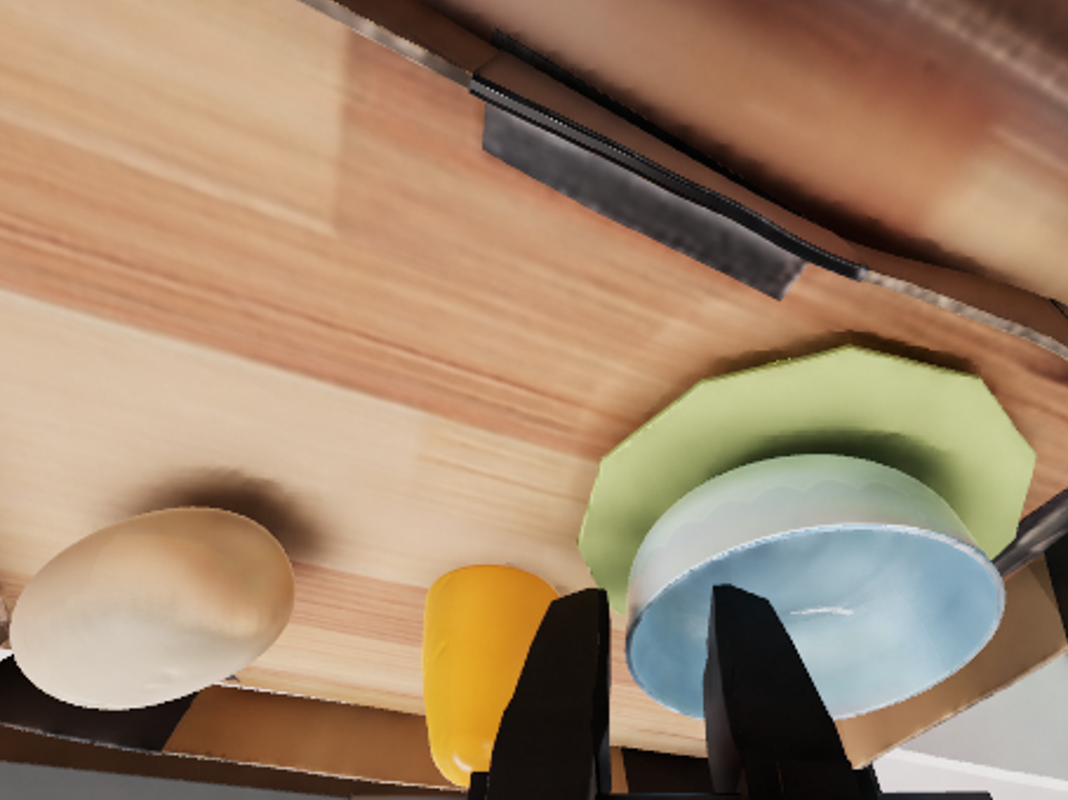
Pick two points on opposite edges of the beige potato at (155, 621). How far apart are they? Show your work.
Physical size ~ 3.7 cm
Edge pixels: (122, 520), (181, 696)
Apparent size = sqrt((181 - 122)**2 + (696 - 520)**2) = 186 px
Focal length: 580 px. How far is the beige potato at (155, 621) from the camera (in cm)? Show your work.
Depth = focal length * physical size / apparent size = 580 * 3.7 / 186 = 11.5 cm
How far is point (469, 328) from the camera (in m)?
0.104
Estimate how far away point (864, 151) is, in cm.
8.5
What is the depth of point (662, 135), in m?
0.083
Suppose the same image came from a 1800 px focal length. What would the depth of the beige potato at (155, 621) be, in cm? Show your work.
Depth = focal length * physical size / apparent size = 1800 * 3.7 / 186 = 35.8 cm
